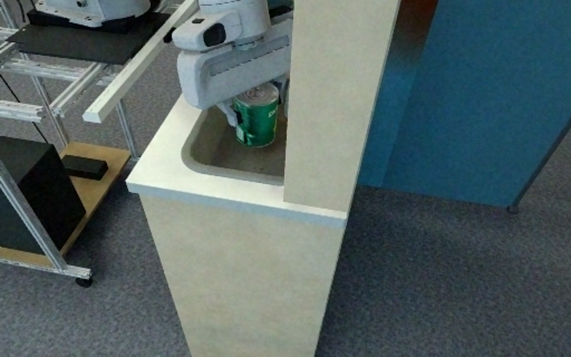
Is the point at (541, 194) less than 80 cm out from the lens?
no
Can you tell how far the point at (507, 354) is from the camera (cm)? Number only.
101.8
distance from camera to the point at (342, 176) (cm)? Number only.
44.7
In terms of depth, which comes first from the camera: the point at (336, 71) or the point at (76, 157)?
point at (336, 71)
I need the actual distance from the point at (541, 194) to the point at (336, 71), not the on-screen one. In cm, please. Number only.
136.8
